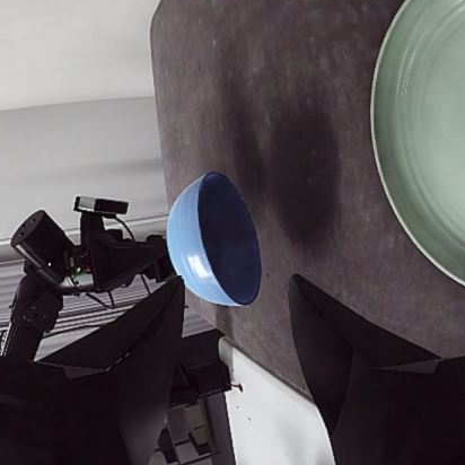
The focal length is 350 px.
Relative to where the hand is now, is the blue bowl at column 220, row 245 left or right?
left

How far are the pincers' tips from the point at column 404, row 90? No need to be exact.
~0.19 m

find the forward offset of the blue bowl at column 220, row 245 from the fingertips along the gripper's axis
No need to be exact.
~0.26 m

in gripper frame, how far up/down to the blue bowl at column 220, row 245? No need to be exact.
0.11 m down

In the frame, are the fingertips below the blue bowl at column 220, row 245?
yes

